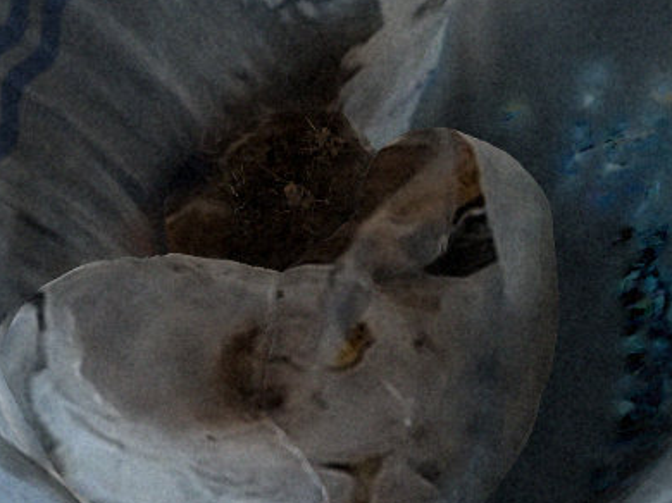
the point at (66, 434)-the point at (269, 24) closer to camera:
point at (66, 434)
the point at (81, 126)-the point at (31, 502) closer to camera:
point at (31, 502)
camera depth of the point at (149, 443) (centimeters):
35.2
